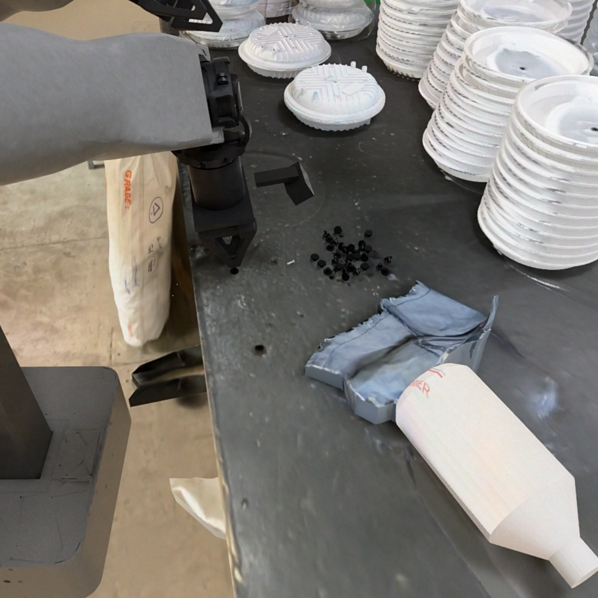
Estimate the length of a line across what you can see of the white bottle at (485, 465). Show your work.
Physical size ≈ 8.5 cm
Endpoints: (451, 493), (530, 431)
Size in the image = √((530 − 451)² + (493 − 431)²) = 100 px
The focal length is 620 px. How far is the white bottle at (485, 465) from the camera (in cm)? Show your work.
Distance from the camera = focal length × physical size ÷ size in the image = 620 × 8.5 ÷ 100 = 52.7 cm
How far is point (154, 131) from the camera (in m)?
0.482
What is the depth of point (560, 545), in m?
0.476
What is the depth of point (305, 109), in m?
0.987
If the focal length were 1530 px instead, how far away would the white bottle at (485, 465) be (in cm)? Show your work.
Distance from the camera = focal length × physical size ÷ size in the image = 1530 × 8.5 ÷ 100 = 130.1 cm
